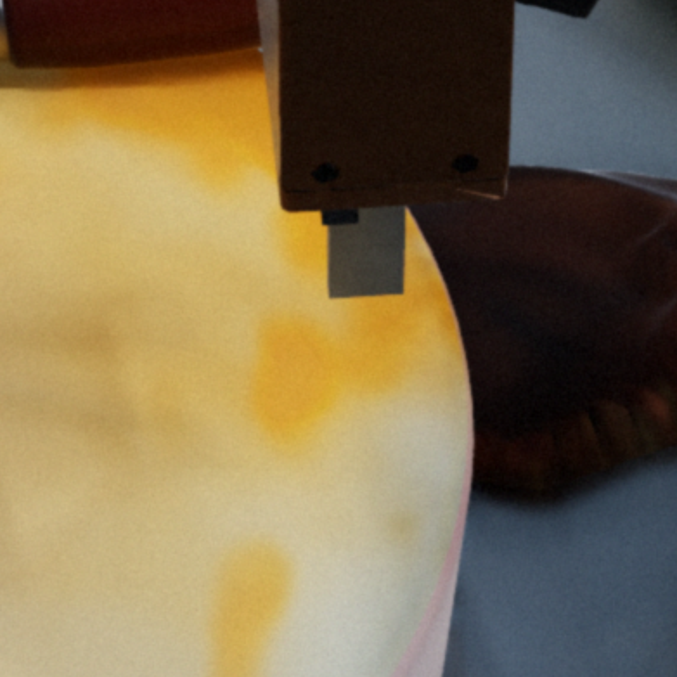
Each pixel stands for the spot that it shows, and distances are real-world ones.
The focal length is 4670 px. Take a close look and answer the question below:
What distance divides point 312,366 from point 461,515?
0.055 metres

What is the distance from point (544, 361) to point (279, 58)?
0.284 meters

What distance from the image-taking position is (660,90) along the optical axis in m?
1.241

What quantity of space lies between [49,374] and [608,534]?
156 millimetres

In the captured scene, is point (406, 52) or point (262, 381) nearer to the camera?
point (406, 52)

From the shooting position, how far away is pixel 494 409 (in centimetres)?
112.3

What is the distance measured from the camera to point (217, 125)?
3.623 feet

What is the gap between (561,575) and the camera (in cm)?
110.6

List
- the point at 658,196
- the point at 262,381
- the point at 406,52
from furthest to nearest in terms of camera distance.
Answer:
1. the point at 658,196
2. the point at 262,381
3. the point at 406,52

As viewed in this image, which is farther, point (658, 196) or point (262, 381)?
point (658, 196)

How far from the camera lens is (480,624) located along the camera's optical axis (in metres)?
1.094

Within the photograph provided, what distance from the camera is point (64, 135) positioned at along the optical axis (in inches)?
43.30

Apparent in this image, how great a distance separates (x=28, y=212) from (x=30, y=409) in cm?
6.6

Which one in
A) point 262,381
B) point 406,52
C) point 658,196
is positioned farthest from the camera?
point 658,196

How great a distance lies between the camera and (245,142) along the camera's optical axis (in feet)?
3.609

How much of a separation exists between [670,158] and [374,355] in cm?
19.7

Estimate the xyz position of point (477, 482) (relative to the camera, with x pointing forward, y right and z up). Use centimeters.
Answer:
(112.9, 3.4, -3.5)

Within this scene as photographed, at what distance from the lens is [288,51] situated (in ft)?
2.824

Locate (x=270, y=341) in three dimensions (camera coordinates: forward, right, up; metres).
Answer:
(1.049, -0.015, -0.001)

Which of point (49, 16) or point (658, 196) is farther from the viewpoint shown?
point (658, 196)

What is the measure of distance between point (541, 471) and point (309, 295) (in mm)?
94

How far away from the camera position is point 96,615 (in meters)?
0.985

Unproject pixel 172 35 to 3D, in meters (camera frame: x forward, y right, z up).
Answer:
(1.102, -0.039, 0.072)
